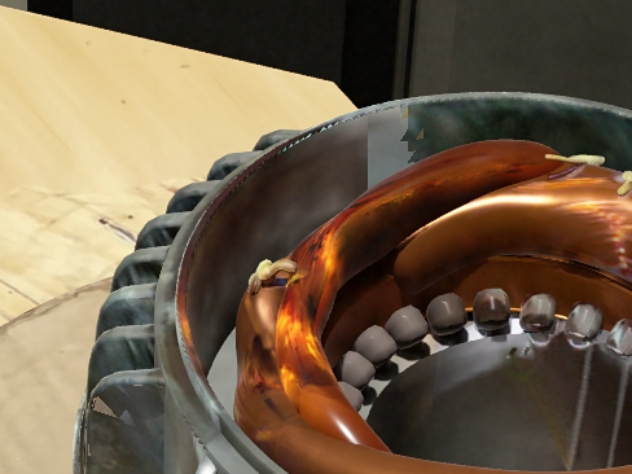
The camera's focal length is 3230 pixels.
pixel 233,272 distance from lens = 0.636 meters
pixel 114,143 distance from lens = 0.837 meters
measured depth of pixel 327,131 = 0.641 meters
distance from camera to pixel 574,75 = 2.117 meters
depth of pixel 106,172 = 0.828 meters
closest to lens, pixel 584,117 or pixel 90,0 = pixel 584,117
